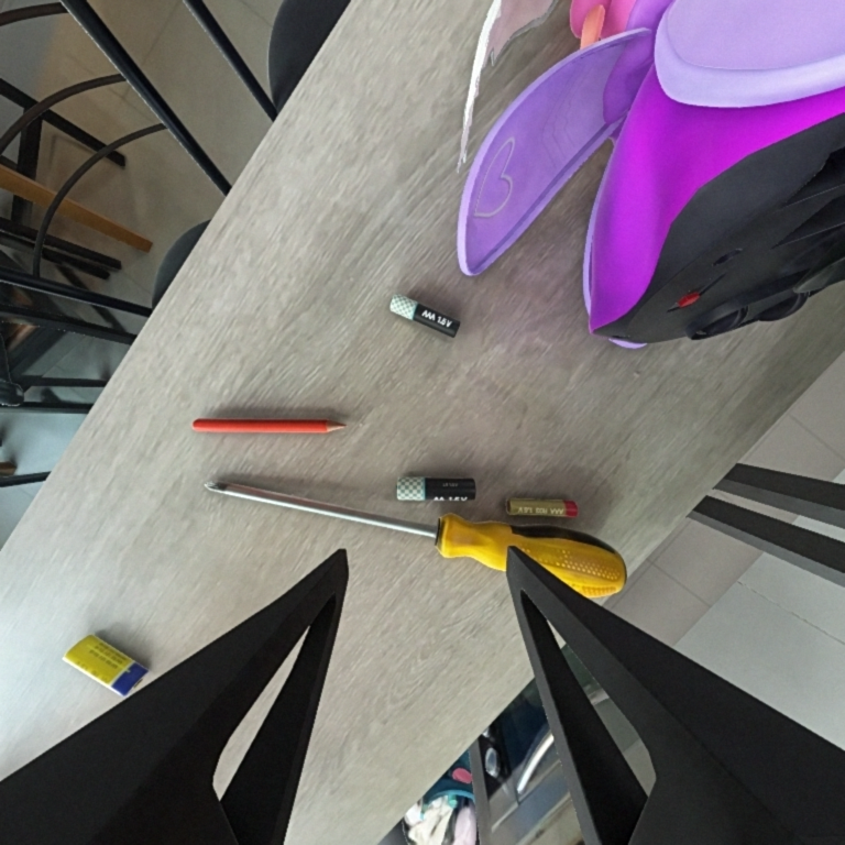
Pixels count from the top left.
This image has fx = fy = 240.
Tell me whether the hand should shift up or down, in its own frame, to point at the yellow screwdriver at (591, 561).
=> In the gripper frame, the vertical direction toward the yellow screwdriver at (591, 561) is down.
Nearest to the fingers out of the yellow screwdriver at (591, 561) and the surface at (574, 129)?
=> Between the yellow screwdriver and the surface at (574, 129), the end effector is closest to the yellow screwdriver.
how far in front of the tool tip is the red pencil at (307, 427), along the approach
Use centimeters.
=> Along the gripper's pointing direction, the red pencil lies ahead of the fingertips by 6.7 centimetres.
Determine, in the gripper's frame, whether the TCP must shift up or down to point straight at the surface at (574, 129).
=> In the gripper's own frame, the vertical direction toward the surface at (574, 129) is up.
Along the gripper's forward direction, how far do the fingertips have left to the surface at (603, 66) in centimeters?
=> The forward distance from the fingertips along the approach axis to the surface at (603, 66) is 5.5 centimetres.
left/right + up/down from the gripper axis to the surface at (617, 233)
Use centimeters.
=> To center the surface at (617, 233) on the tool axis, the gripper moves 7.7 centimetres to the right and 12.8 centimetres up.
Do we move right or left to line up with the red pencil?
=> Relative to the end effector, the red pencil falls on the left.
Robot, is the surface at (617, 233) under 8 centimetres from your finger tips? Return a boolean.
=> False
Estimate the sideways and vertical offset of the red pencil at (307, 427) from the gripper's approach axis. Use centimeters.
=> To line the gripper up with the red pencil at (307, 427) in its own frame, it should move 7.4 centimetres to the left and 3.6 centimetres up.
